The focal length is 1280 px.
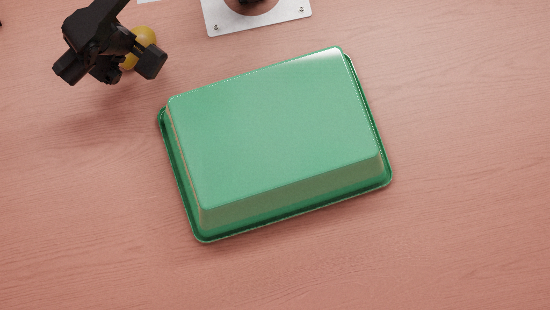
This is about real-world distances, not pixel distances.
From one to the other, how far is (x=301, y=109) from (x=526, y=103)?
470 mm

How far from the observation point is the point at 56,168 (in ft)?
8.34

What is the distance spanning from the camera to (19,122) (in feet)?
8.45

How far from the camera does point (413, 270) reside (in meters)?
2.46

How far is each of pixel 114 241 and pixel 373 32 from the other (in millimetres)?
675

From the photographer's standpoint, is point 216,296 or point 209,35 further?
point 209,35

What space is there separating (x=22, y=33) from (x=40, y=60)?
0.238ft

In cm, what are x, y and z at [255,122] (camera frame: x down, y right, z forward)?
(-6.1, -3.6, 242.4)

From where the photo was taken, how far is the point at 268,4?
2639mm

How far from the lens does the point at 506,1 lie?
8.617 feet

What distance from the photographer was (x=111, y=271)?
247.3 cm

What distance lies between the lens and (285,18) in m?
2.62

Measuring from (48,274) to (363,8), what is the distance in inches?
32.87

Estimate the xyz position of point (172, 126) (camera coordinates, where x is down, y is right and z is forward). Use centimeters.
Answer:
(-5.4, -19.7, 245.2)

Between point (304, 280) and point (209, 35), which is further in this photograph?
point (209, 35)

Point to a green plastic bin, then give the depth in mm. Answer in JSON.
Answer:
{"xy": [276, 139], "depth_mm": 2412}

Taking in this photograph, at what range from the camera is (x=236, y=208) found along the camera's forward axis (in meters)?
2.41
